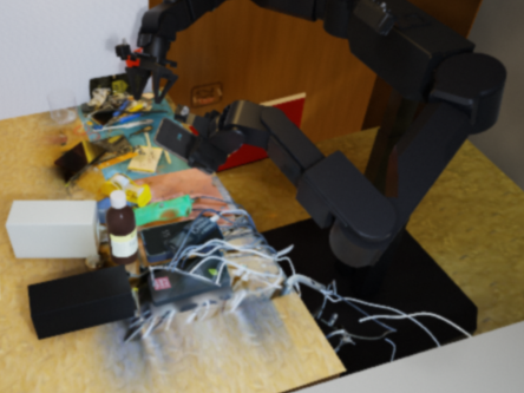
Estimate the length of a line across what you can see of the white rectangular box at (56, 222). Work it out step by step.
Physical span ≈ 11.7 cm
Endpoints: (56, 200), (56, 258)
Apparent span = 258 - 200 = 58 px
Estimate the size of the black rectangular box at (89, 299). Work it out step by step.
Physical span ≈ 16.9 cm
Endpoints: (30, 313), (131, 290)
Apparent span = √((131 - 30)² + (313 - 290)²) = 104 px
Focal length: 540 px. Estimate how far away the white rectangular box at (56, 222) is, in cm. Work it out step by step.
Distance = focal length · physical span / apparent span = 540 · 11.7 / 58 = 108.9 cm
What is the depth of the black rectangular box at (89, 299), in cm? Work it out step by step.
Distance = focal length · physical span / apparent span = 540 · 16.9 / 104 = 87.8 cm
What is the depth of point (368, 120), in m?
2.78
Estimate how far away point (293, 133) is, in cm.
96.3
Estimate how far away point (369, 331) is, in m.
1.65
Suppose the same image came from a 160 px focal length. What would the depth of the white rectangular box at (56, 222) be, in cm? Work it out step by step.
Distance = focal length · physical span / apparent span = 160 · 11.7 / 58 = 32.3 cm
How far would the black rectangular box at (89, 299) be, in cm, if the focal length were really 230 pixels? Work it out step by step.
Distance = focal length · physical span / apparent span = 230 · 16.9 / 104 = 37.4 cm
